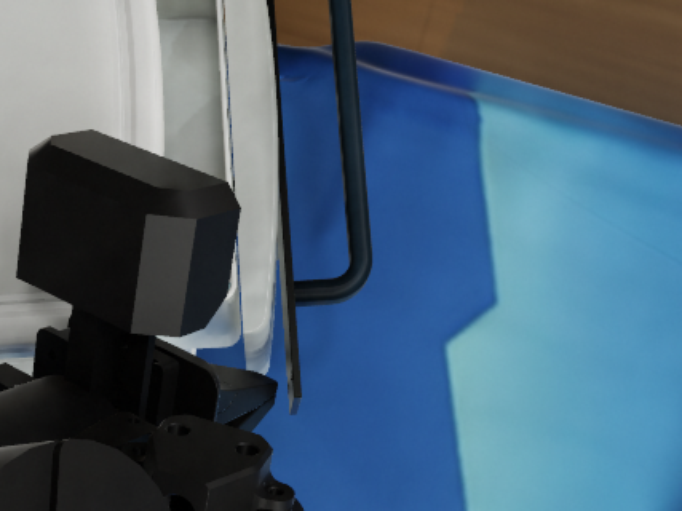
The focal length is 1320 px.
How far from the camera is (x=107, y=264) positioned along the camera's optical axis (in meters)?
0.34

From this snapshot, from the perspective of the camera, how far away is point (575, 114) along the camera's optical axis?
2.200 ft

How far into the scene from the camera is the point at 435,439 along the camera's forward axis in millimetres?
604

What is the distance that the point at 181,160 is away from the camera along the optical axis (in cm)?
52.5

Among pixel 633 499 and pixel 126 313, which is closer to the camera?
pixel 126 313

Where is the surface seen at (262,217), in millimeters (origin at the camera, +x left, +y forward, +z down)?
(26, 432, -12)

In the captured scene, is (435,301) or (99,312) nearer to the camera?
(99,312)

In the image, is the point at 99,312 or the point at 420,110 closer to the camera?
the point at 99,312

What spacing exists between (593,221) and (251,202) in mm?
254

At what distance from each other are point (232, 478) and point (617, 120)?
1.367ft

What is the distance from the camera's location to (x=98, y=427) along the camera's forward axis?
347mm

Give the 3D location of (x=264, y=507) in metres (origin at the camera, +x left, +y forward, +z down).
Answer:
(0.019, 0.320, 0.061)

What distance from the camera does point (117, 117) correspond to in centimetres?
42.6

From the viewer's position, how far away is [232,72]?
0.45 metres

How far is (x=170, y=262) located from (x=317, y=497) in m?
0.28

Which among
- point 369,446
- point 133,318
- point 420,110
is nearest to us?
point 133,318

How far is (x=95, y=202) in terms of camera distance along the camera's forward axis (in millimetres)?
343

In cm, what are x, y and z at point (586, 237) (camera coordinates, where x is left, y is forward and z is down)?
(-11.8, 63.6, -0.9)

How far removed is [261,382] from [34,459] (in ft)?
0.65

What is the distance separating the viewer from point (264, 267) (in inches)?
16.85

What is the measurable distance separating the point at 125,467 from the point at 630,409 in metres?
0.40

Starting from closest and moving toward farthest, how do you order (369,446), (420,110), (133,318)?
(133,318) → (369,446) → (420,110)
